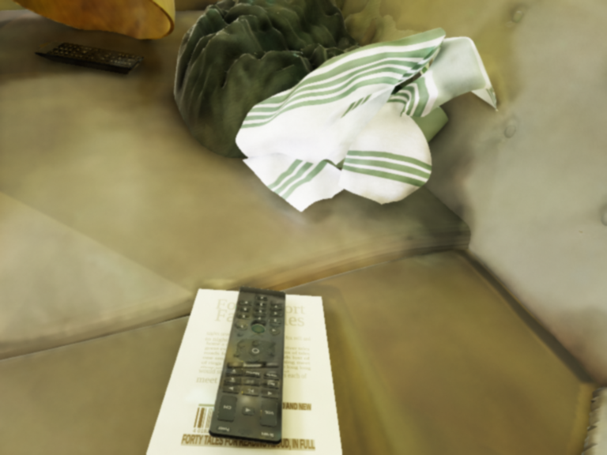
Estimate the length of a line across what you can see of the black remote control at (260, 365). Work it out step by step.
Physical span ~ 4.5 cm
Edges: (223, 361), (283, 368)
Span in pixels = sqrt((283 - 223)**2 + (368 - 361)**2) = 60 px
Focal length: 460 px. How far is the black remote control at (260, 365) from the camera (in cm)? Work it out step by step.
Distance from the camera = focal length * physical span / span in pixels = 460 * 4.5 / 60 = 34.5 cm
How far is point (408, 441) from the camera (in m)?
0.390
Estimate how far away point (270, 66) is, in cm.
61.6
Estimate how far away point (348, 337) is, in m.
0.465
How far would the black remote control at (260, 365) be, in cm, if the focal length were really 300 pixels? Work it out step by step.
Distance from the camera = focal length * physical span / span in pixels = 300 * 4.5 / 60 = 22.5 cm
